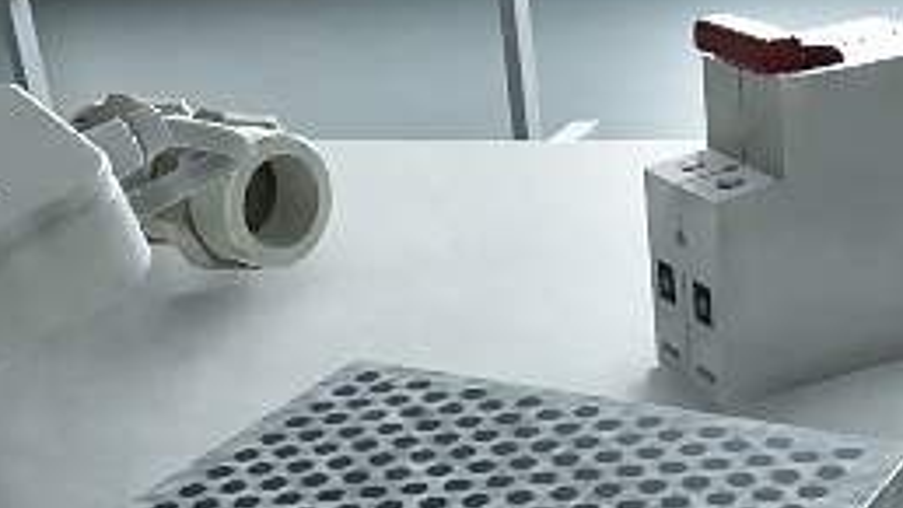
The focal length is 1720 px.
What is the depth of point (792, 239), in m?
0.360
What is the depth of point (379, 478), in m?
0.267
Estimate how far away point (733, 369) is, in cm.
36.6
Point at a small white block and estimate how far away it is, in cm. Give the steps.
Location: (862, 229)
Endpoints: (834, 25), (834, 377)
Size in the image = 377 - 25 = 352 px
Actual size ~ 7.6 cm
Depth = focal length * actual size / size in the image = 1720 * 7.6 / 352 = 37.1 cm
